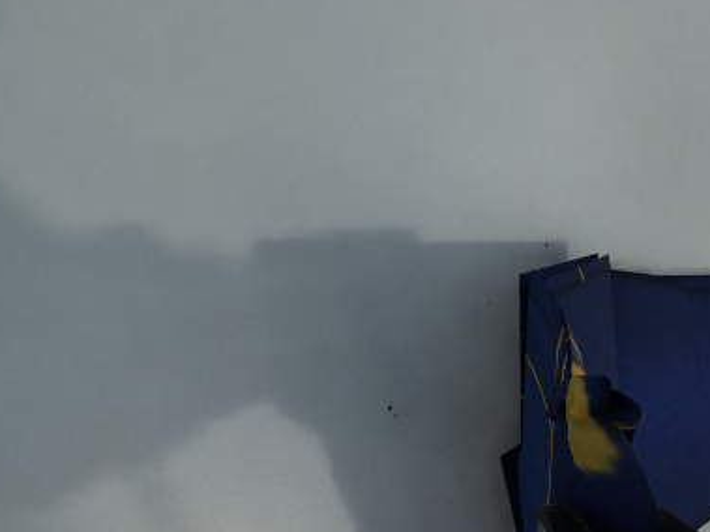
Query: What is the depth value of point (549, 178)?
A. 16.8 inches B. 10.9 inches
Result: B.
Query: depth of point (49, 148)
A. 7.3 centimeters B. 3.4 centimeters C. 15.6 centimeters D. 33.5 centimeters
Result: C.
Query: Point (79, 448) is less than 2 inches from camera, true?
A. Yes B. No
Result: B.
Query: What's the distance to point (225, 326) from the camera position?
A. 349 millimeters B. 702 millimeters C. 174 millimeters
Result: C.
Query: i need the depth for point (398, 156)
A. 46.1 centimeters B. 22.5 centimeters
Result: B.
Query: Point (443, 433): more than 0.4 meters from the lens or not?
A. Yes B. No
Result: B.
